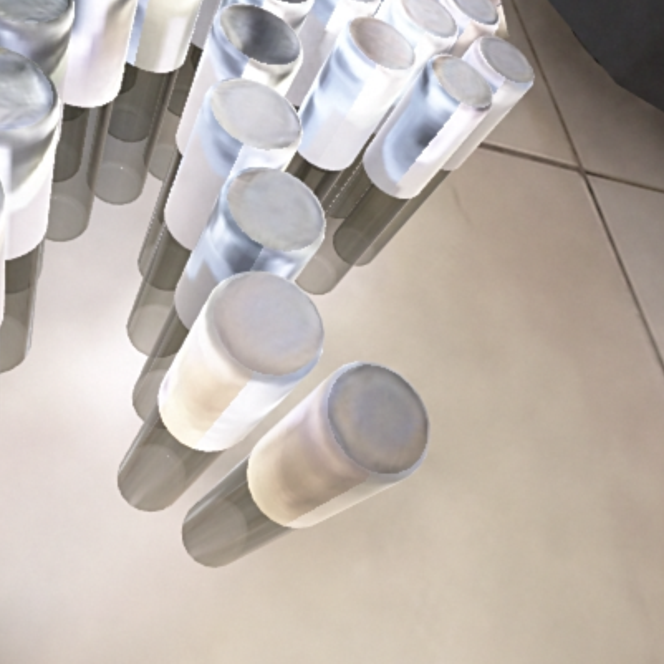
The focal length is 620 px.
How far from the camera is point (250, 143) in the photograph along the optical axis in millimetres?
98

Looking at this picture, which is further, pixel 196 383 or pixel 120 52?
pixel 120 52

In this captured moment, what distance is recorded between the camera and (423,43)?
13.7cm

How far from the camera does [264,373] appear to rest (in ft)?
0.264

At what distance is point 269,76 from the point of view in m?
0.109

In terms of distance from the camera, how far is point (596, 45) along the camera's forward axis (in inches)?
10.65

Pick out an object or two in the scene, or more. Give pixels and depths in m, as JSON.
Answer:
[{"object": "small cylinder", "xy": [419, 138], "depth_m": 0.137}]

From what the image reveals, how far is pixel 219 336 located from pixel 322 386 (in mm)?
16

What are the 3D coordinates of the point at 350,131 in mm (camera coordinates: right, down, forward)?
(4, -45, 136)

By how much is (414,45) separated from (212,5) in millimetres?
47

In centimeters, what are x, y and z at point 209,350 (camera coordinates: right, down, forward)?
(-1.6, 0.2, 8.1)

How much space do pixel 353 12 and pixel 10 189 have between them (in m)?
0.082

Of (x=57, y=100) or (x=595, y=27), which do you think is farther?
(x=595, y=27)

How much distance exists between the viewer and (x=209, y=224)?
0.095 meters

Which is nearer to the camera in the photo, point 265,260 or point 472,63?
point 265,260

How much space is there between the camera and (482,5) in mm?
152

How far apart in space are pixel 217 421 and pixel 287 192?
36mm

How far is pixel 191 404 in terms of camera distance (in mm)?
93
